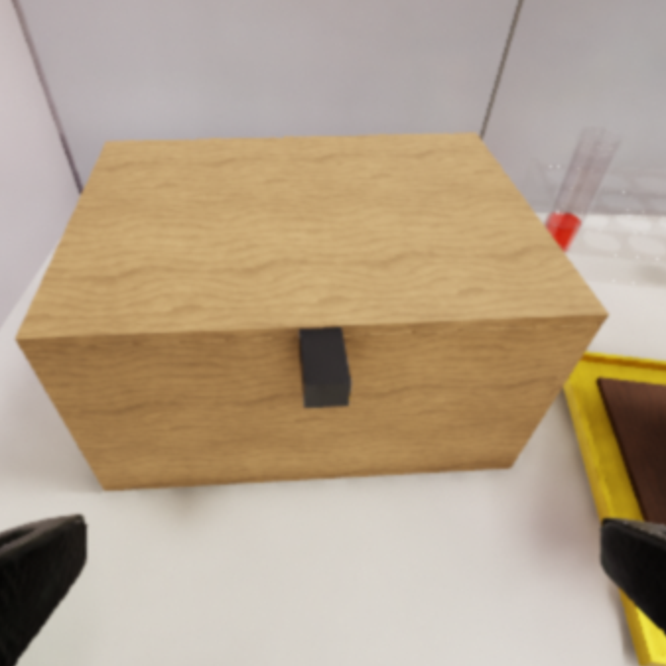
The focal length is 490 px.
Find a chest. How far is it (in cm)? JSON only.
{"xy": [432, 272], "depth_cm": 23.1}
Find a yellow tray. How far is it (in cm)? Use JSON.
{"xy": [611, 483], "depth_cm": 29.6}
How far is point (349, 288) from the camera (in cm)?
22.3
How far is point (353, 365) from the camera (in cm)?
22.6
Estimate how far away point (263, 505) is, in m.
0.291
